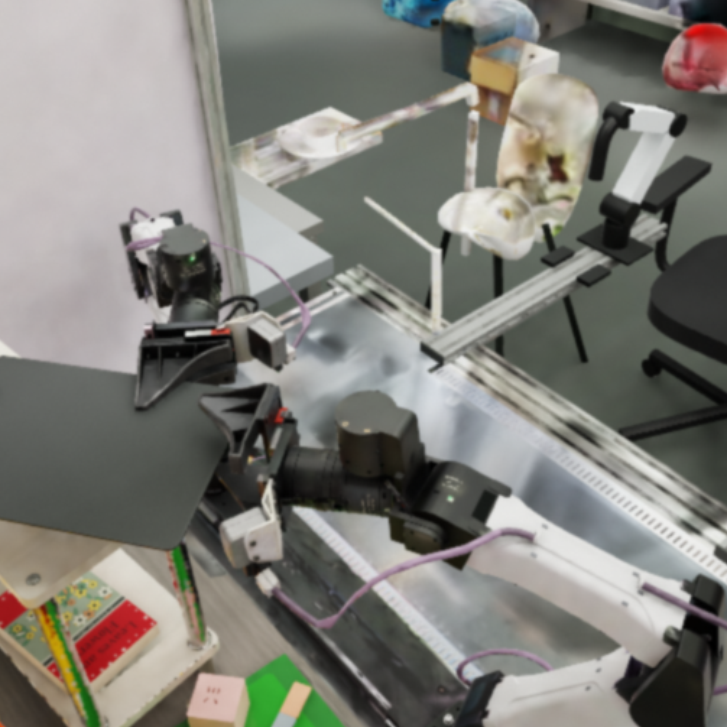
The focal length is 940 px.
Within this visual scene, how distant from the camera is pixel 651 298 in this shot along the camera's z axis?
230.8 centimetres

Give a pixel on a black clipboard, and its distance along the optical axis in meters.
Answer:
(93, 431), 0.960 meters

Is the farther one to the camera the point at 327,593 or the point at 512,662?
the point at 327,593

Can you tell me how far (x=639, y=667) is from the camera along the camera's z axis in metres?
0.89

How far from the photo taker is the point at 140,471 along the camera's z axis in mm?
916

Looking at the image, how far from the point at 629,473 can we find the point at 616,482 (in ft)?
0.10

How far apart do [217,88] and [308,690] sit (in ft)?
2.93

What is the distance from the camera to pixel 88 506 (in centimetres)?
88.4

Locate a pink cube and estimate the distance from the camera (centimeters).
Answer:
[221, 708], 113.9 centimeters

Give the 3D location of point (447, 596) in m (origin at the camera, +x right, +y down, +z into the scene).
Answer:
(0.115, 0.322, 1.324)

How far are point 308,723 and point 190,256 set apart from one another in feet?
1.95

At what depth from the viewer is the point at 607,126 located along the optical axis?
5.568 ft

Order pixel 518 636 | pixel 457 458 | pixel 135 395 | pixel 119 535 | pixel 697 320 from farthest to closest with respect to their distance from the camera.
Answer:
1. pixel 697 320
2. pixel 457 458
3. pixel 518 636
4. pixel 135 395
5. pixel 119 535

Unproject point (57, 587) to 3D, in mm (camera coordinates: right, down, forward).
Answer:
(-306, 224, 937)

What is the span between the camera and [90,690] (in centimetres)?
106.6

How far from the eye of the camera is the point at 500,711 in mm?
992

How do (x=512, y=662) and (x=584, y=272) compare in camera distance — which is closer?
(x=512, y=662)

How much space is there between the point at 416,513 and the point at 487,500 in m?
0.06

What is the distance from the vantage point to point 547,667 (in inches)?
43.51
